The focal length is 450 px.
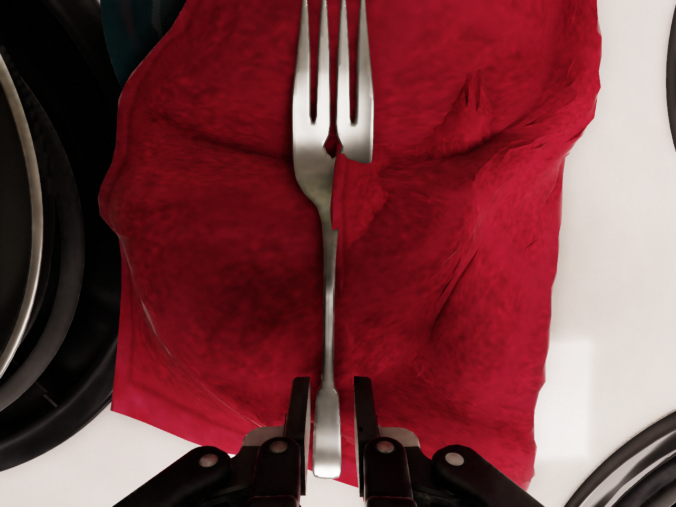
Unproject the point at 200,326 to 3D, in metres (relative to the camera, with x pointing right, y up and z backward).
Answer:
(-0.049, -0.026, -0.162)

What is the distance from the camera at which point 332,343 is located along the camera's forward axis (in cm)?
16.8

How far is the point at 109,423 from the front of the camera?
197 mm

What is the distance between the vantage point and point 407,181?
0.485 ft

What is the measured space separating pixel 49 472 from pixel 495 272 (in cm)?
21.1

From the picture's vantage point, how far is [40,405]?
203 mm

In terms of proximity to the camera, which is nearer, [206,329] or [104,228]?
[206,329]

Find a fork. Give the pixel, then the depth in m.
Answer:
[317,178], 0.159 m

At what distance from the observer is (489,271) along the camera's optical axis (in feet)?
0.506

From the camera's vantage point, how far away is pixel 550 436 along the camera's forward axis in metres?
0.199

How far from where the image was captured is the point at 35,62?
177 mm

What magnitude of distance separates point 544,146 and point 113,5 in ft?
0.475

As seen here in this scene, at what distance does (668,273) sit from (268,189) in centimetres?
16.5

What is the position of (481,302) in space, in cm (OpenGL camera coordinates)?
(5.1, -1.7, -15.8)

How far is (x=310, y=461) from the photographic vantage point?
0.646 feet

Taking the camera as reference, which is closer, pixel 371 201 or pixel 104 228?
pixel 371 201

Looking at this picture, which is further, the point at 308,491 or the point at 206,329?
the point at 308,491

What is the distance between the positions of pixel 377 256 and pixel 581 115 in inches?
3.07
